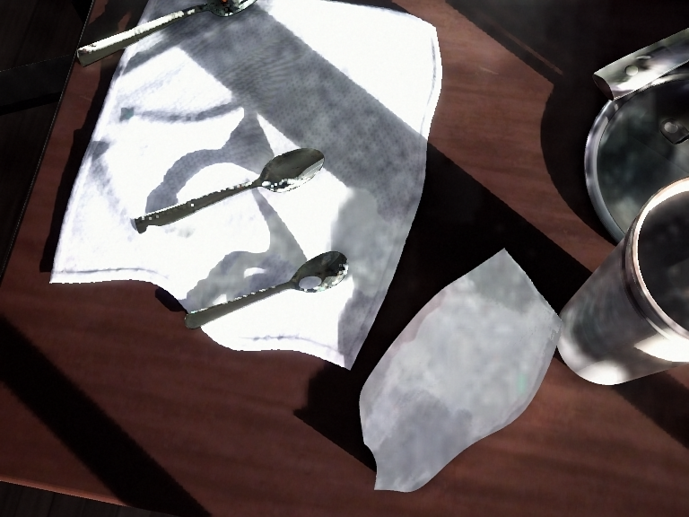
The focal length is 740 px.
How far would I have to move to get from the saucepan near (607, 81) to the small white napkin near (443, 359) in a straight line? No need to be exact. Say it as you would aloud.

Twenty-three centimetres.

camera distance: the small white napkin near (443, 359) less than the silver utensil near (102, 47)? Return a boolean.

True

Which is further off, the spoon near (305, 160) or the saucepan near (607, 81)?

The spoon.

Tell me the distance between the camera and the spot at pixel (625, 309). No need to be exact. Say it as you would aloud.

Forty centimetres.

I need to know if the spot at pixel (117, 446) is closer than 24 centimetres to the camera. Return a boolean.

False

